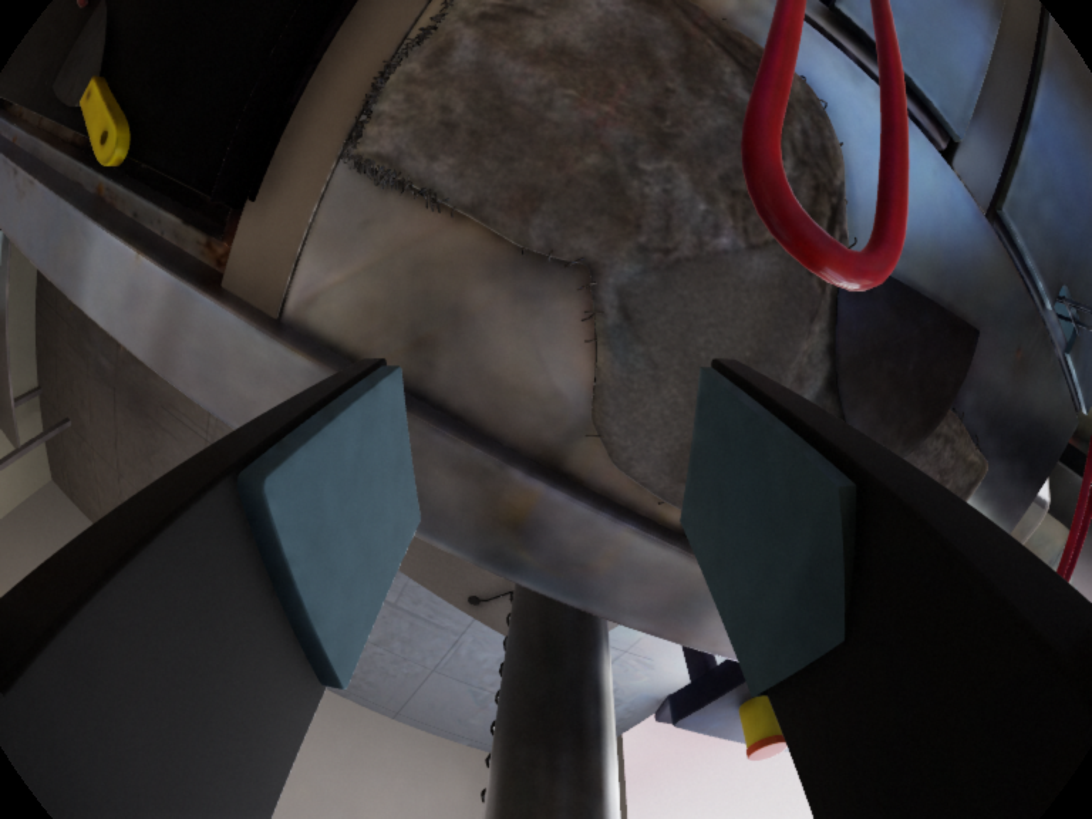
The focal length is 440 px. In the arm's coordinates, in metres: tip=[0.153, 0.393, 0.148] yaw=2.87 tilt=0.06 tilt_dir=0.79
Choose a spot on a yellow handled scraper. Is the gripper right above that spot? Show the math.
Yellow handled scraper: pixel (118, 150)
Spot straight below the gripper: (560, 303)
Offset right in the image ~ -0.286 m
Offset up in the image ~ 0.133 m
Image right, in the arm's axes = (cos(yaw), sin(yaw)) = (cos(2.87), sin(2.87)) = (-0.963, 0.268)
Image up, in the arm's axes = (-sin(yaw), cos(yaw)) = (-0.268, -0.963)
Move = offset right * image right + offset up * image up = -0.286 * (-0.963, 0.268) + 0.133 * (-0.268, -0.963) = (0.240, -0.205) m
New position = tip + move = (0.153, 0.393) + (0.240, -0.205) = (0.393, 0.188) m
Distance to move = sqrt(0.240**2 + (-0.205)**2) = 0.316 m
Lined up (within 0.02 m)? 0.316 >= 0.02, so no
